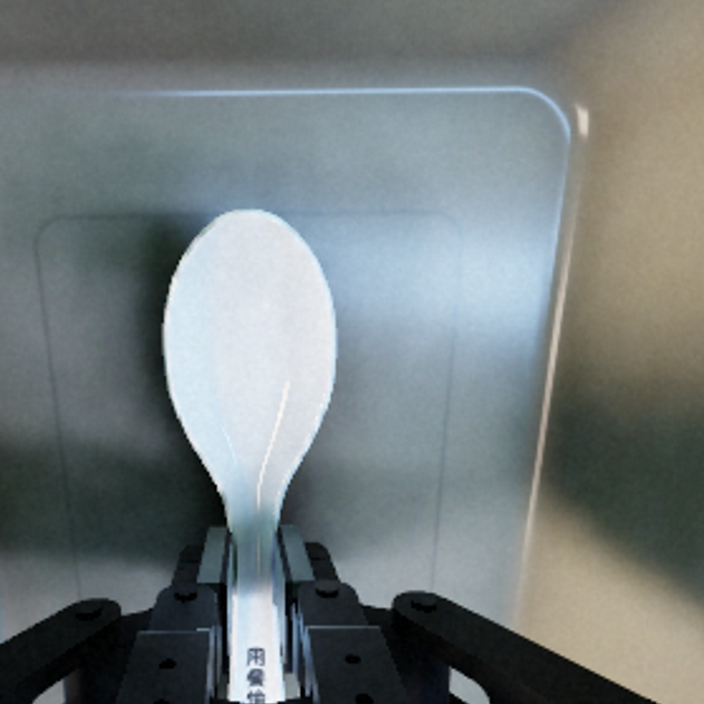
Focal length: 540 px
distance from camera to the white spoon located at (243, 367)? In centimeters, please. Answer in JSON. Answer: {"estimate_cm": 13.6}
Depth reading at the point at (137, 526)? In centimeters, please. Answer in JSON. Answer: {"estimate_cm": 14.7}
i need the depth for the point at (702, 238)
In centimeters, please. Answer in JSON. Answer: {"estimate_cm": 12.7}
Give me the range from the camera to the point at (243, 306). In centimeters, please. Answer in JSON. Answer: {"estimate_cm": 12.9}
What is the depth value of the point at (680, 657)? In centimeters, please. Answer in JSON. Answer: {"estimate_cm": 12.9}
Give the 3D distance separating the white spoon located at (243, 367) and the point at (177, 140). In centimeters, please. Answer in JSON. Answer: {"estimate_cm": 5.7}
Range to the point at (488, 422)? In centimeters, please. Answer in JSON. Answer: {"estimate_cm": 16.3}
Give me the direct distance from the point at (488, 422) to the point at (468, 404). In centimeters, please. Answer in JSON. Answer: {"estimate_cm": 0.8}
